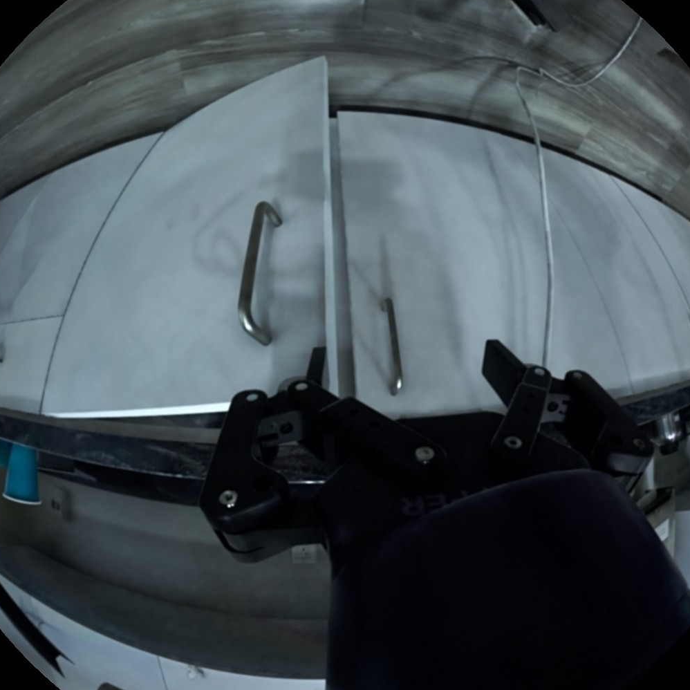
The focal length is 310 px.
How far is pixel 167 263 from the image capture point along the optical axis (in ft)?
0.861

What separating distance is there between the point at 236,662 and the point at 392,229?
2.982ft

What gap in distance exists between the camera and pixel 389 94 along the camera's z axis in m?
0.620

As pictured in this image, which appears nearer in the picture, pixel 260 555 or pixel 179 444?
pixel 260 555

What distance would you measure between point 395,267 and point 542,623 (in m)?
0.394

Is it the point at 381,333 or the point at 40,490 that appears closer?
the point at 381,333

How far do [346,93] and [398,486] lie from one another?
88.7cm

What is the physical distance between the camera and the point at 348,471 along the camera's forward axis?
0.251ft

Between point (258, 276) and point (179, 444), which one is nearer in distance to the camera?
point (258, 276)

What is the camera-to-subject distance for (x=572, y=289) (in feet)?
1.310

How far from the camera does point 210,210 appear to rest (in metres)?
0.274

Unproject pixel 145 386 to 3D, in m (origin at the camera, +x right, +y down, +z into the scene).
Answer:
(-0.159, 0.033, 0.208)

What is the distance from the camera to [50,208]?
0.451 metres

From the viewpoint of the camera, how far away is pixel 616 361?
350 mm

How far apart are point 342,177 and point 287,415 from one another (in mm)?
471

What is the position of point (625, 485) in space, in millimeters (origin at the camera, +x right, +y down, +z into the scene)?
(93, 46, 63)

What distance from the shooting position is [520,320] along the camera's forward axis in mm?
366
